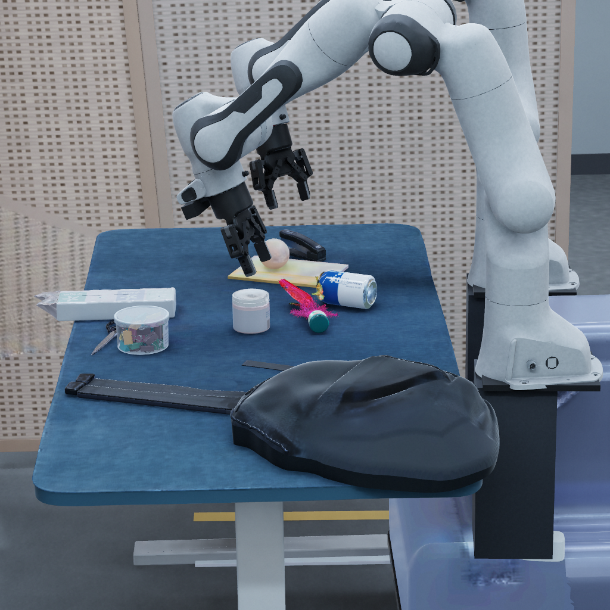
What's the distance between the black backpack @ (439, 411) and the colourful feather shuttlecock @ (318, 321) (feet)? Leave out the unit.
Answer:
2.0
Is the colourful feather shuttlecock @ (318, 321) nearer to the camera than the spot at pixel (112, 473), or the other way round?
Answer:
spot at pixel (112, 473)
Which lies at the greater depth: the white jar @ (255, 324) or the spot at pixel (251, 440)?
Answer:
white jar @ (255, 324)
